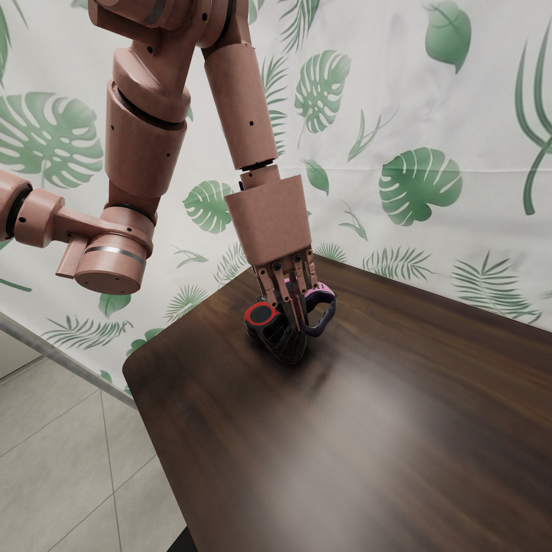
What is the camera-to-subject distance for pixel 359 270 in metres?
0.596

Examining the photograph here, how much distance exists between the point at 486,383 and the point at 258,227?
1.445ft

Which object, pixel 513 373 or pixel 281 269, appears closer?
pixel 281 269

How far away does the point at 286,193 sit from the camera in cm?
22.2

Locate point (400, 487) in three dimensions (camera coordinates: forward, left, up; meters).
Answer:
(0.269, -0.161, -0.273)

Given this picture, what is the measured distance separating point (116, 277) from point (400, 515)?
1.455 ft

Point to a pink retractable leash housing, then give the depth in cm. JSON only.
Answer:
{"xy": [324, 296], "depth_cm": 34.3}

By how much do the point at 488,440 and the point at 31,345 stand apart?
0.946m

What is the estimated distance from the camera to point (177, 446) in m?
0.348

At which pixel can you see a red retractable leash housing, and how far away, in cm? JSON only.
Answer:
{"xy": [266, 317], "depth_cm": 44.1}

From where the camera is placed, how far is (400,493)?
10.44 inches

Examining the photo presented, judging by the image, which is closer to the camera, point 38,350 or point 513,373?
point 513,373

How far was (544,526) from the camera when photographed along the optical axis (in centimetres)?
22.9

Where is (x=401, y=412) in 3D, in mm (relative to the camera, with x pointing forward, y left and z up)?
(328, -198, -215)

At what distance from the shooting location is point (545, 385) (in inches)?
12.70

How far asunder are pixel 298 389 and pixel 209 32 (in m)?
0.461

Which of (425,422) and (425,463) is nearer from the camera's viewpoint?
(425,463)

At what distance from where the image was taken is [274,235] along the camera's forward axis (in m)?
0.232

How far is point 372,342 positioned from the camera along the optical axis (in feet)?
1.394
